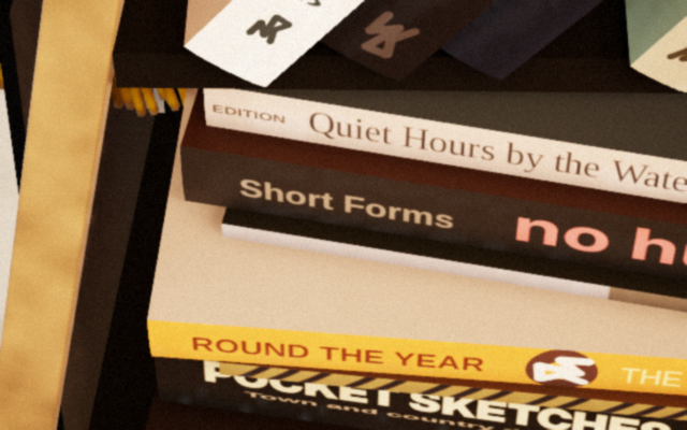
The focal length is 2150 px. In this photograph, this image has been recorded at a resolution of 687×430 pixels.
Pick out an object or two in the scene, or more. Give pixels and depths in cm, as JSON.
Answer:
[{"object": "book", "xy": [249, 282], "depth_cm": 57.1}]

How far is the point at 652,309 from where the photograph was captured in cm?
56.6

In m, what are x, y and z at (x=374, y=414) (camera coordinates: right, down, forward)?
(0.008, 0.055, 0.596)

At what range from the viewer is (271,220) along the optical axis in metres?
0.576

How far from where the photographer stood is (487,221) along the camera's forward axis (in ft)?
1.839

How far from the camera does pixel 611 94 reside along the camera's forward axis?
1.810 ft

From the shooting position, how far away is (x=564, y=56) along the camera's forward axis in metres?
0.494

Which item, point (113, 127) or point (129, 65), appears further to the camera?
point (113, 127)

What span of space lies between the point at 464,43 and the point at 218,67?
0.059 metres

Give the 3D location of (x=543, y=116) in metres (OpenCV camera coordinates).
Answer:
(0.051, -0.025, 0.547)

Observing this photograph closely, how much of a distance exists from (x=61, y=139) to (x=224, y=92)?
5.4cm

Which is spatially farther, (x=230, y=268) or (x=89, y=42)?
(x=230, y=268)

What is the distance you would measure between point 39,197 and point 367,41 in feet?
0.340

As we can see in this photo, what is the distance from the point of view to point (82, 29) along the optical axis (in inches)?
19.31

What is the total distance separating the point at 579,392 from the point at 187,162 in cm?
12.0

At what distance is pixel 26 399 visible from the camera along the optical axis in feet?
1.943

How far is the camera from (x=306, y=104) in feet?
1.808

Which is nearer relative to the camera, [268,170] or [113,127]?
[268,170]
